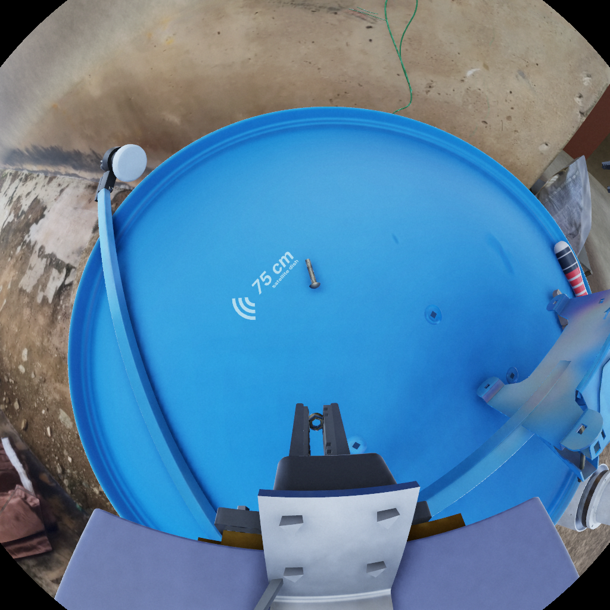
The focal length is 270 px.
the metal mounting bracket near [541, 399] z-depth: 123 millimeters
the point at [351, 166] depth estimate: 277 millimeters
3D distance between the point at [351, 166] and the metal mounting bracket near [541, 399]: 293 millimeters
depth to the point at [323, 360]: 221 millimeters
camera depth of the point at [367, 279]: 237 millimeters
the point at [358, 214] depth from viewpoint: 255 millimeters
farther item, the point at [139, 351] vs the point at [368, 118]: the point at [368, 118]
